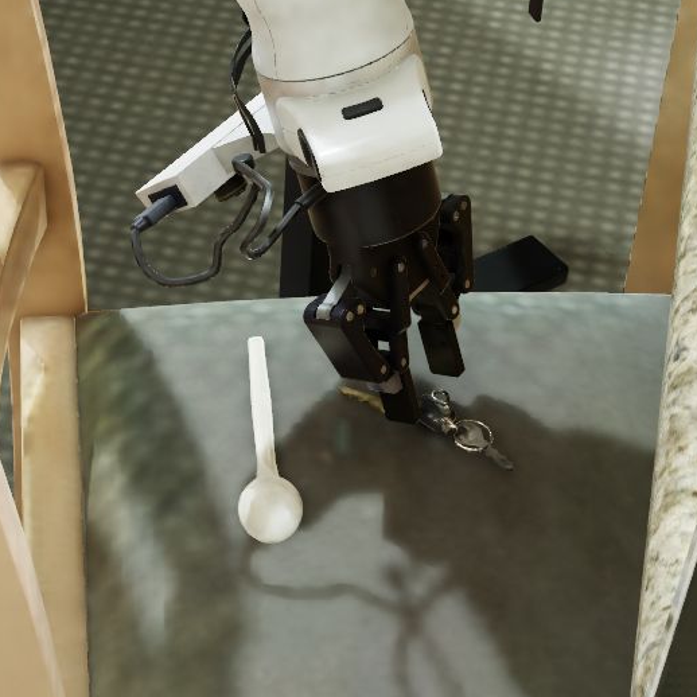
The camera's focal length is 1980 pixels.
1. What is the depth separation between the surface at 158,664 and the surface at 596,322, the farther of the two in m?
Around 0.235 metres
2. Between the surface at 482,677 and the surface at 35,254, which is further from where the shot was taken?
The surface at 35,254
3. Find the depth of the white plastic spoon located at 272,502. (in m)
Around 1.115 metres
